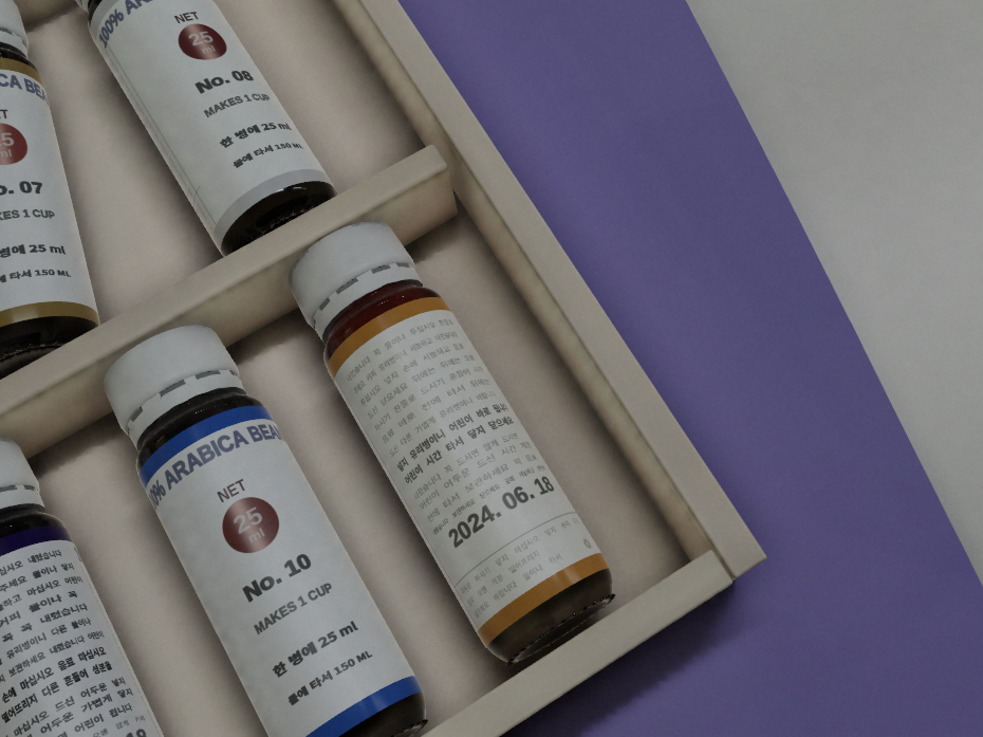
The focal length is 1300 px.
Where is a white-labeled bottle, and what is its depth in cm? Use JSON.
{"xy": [29, 276], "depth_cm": 22.7}
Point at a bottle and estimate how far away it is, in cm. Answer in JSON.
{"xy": [473, 448], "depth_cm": 21.2}
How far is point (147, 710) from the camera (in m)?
0.208
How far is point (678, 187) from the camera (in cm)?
25.8
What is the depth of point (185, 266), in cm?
25.2
